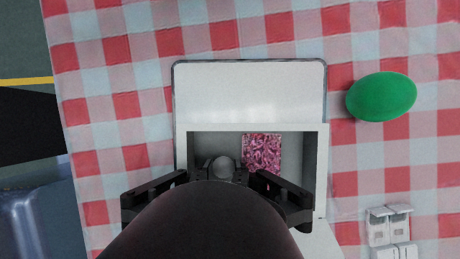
what's the side-to-side gap from the fingers to the white folding stand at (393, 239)
Measure in centimeters.

26.4 centimeters to the right.

Project the fingertip-to-white folding stand vector onto the approach axis: how long is it (centimeters)?

2.7 centimeters.

